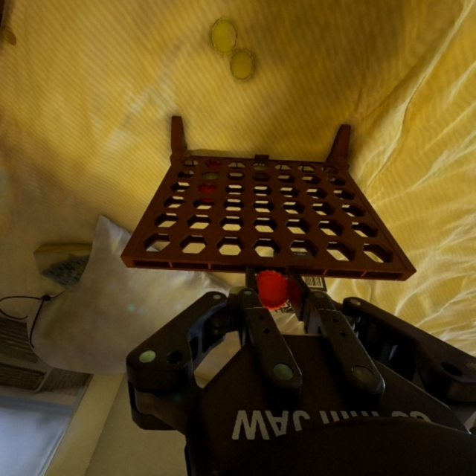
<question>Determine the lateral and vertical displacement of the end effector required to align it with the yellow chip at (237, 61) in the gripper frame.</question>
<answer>Move the gripper 28 millimeters left and 238 millimeters up.</answer>
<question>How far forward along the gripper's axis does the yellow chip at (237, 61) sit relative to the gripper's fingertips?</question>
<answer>Approximately 152 millimeters.</answer>
